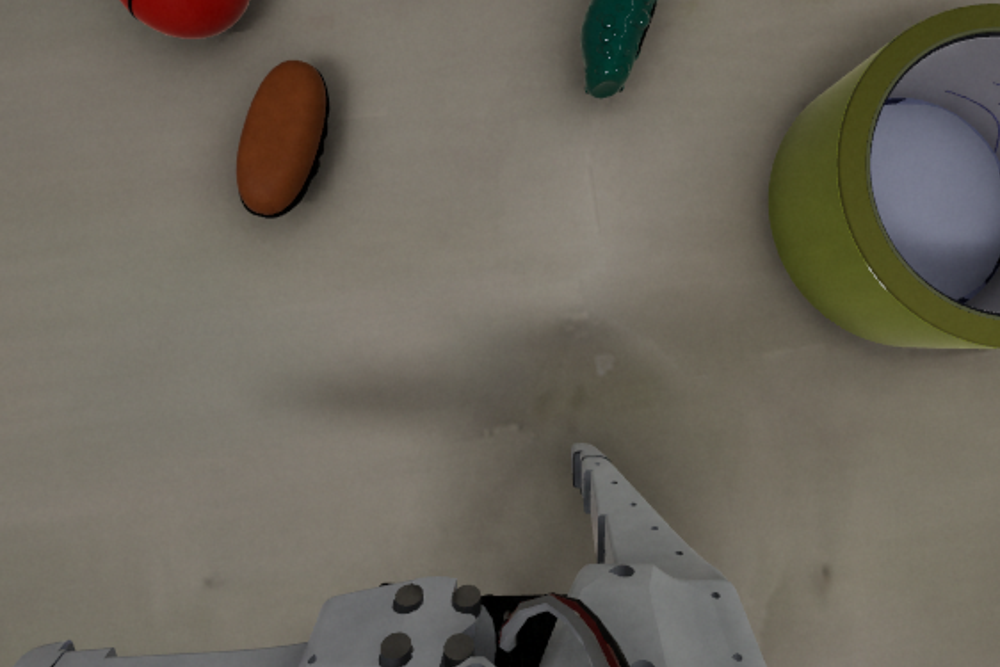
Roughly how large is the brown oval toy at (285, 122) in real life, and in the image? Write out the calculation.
Real size ≈ 5.0 cm
Edge pixels: (267, 218), (298, 60)
Size in pixels = √((298 − 267)² + (218 − 60)²) = 161 px
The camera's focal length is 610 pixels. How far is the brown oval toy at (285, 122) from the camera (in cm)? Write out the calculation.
Depth = focal length × real size ÷ size in pixels = 610 × 5.0 ÷ 161 = 18.9 cm
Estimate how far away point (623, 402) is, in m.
0.20
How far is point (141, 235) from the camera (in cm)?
20.1
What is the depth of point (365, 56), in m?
0.21
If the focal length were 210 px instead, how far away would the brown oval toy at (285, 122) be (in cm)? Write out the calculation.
Depth = focal length × real size ÷ size in pixels = 210 × 5.0 ÷ 161 = 6.5 cm
